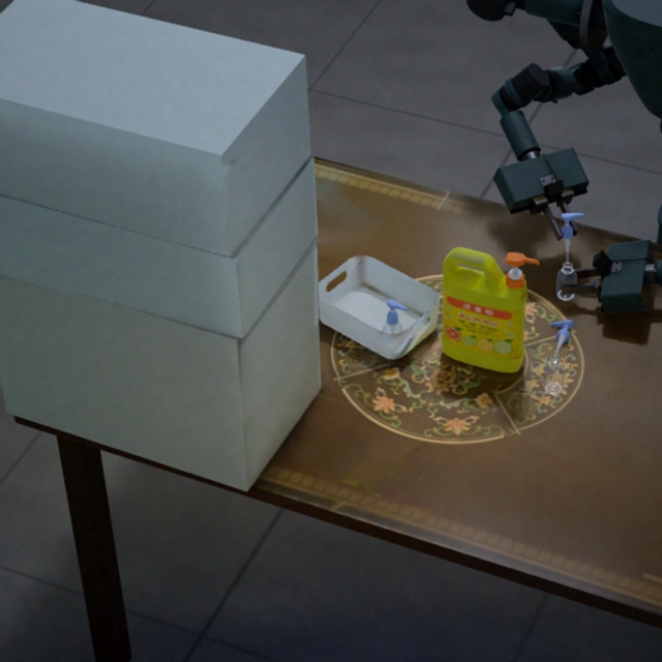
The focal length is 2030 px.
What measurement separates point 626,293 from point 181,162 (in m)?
0.979

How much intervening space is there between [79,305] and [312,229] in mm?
394

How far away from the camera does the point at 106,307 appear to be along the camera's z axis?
3203 mm

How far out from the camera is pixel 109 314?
10.536 feet

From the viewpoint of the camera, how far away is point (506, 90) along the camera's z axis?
366.6 centimetres

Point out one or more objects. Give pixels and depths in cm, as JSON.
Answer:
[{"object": "white box", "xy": [46, 358], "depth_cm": 335.5}, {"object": "yellow jug", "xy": [494, 321], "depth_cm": 345.5}, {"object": "clear small bottle", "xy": [554, 366], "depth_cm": 345.4}]

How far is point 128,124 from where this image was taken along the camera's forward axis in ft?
9.674

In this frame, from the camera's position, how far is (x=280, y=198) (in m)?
3.115

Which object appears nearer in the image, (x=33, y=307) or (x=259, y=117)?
(x=259, y=117)

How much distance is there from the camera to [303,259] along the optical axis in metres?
3.273

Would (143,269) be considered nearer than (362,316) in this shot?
Yes

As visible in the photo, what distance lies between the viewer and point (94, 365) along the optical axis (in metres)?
3.309

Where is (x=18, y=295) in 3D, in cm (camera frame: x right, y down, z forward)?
(-50.7, -5.8, 328.2)

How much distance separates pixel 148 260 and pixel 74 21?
1.308 ft

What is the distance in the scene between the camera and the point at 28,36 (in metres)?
3.129

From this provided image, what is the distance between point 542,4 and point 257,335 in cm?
88.5

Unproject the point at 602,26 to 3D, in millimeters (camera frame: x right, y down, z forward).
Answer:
(481, -540, 3593)

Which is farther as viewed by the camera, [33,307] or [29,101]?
[33,307]
